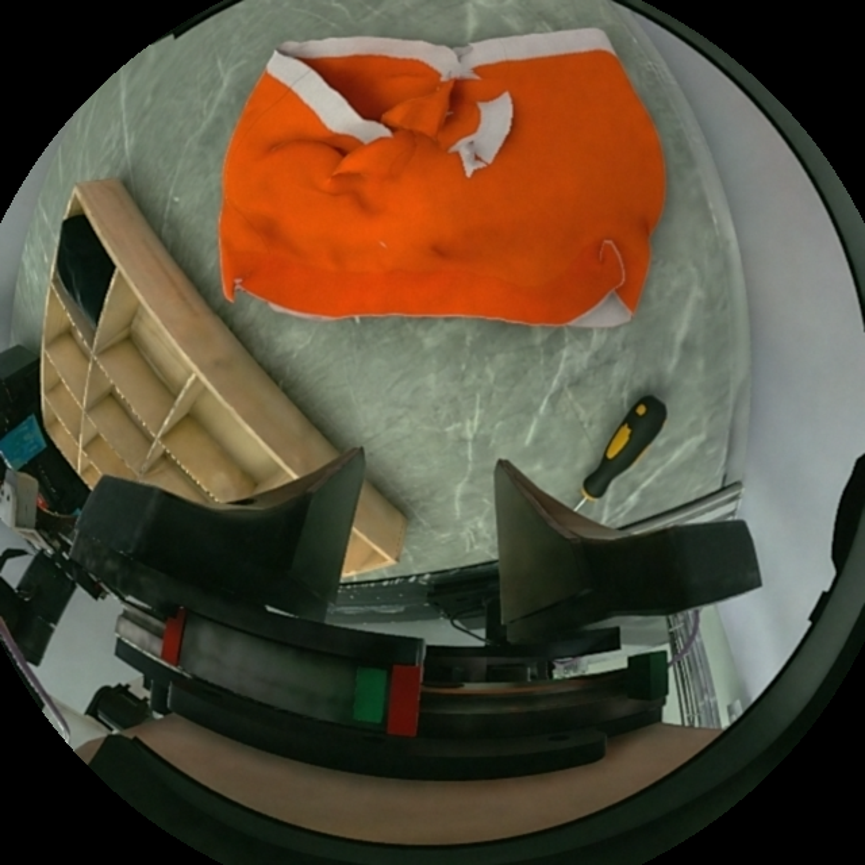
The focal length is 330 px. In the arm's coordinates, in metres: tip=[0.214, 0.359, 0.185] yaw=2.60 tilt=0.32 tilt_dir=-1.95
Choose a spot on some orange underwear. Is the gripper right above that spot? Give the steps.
Orange underwear: at (316, 150)
Where the gripper would land: (445, 366)
Gap right in the picture ≈ -0.072 m
Gap up in the picture ≈ 0.140 m
Picture right, in the arm's axes = (cos(yaw), sin(yaw)) = (cos(2.60), sin(2.60)) = (-0.857, 0.516)
Picture up, in the arm's axes = (-sin(yaw), cos(yaw)) = (-0.516, -0.857)
Move = gap right × picture right + gap up × picture up = -0.072 × (-0.857, 0.516) + 0.140 × (-0.516, -0.857) = (-0.011, -0.157) m
Goal = tip + move = (0.214, 0.359) + (-0.011, -0.157) = (0.203, 0.202) m
Distance to move = √((-0.011)² + (-0.157)²) = 0.157 m
Lined up (within 0.02 m)? 0.157 ≥ 0.02, so no
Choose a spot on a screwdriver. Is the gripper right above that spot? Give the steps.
Screwdriver: at (639, 431)
Where the gripper would land: (445, 366)
Gap right in the picture ≈ 0.140 m
Gap up in the picture ≈ -0.020 m
Picture right, in the arm's axes = (cos(yaw), sin(yaw)) = (cos(2.60), sin(2.60)) = (-0.857, 0.516)
Picture up, in the arm's axes = (-sin(yaw), cos(yaw)) = (-0.516, -0.857)
Move = gap right × picture right + gap up × picture up = 0.140 × (-0.857, 0.516) + (-0.020) × (-0.516, -0.857) = (-0.110, 0.089) m
Goal = tip + move = (0.214, 0.359) + (-0.110, 0.089) = (0.104, 0.448) m
Distance to move = √((-0.110)² + 0.089²) = 0.141 m
Lined up (within 0.02 m)? 0.141 ≥ 0.02, so no
